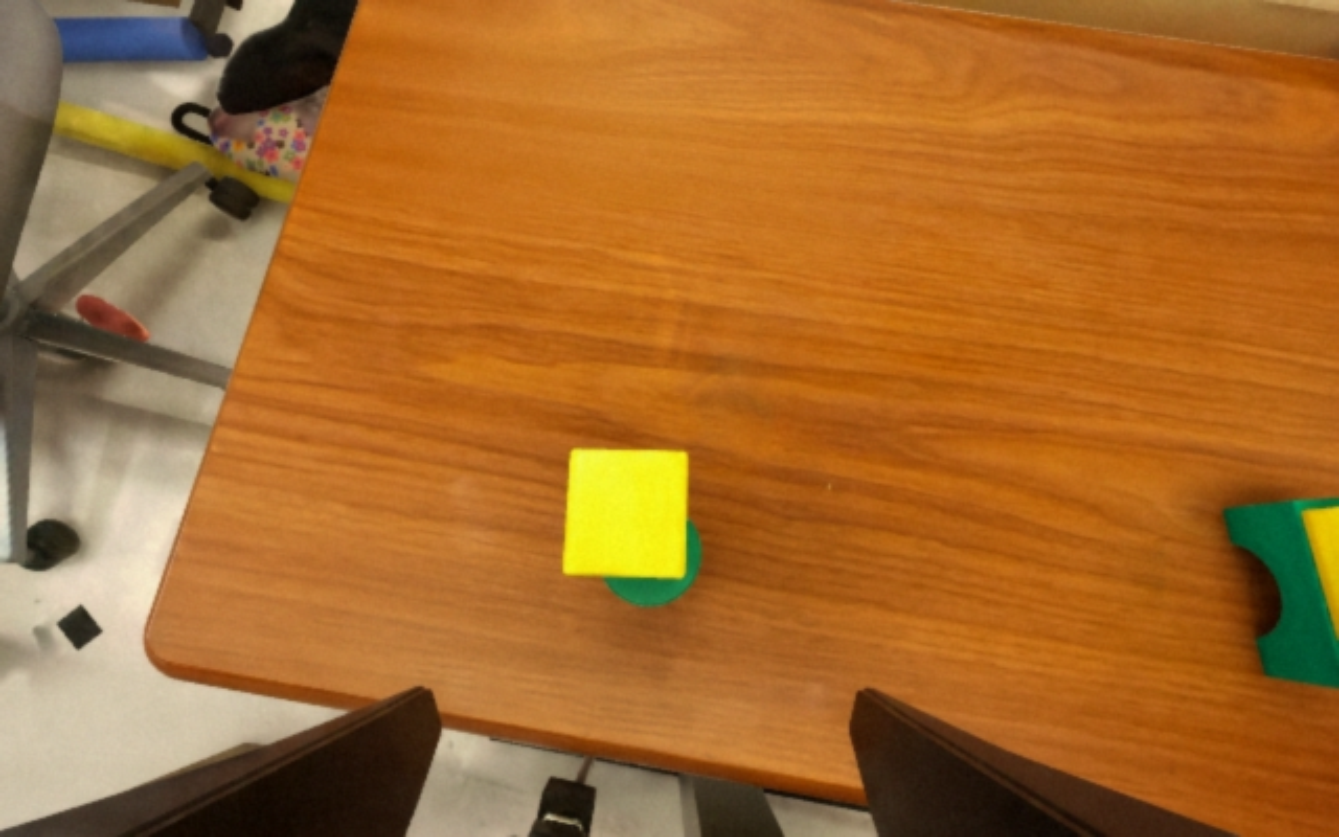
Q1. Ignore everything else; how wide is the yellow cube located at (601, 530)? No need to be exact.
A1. 0.03m

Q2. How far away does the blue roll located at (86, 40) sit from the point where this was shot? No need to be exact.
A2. 1.11m

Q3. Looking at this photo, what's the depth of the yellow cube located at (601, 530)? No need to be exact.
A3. 0.15m

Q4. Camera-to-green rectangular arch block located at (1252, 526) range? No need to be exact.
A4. 0.23m

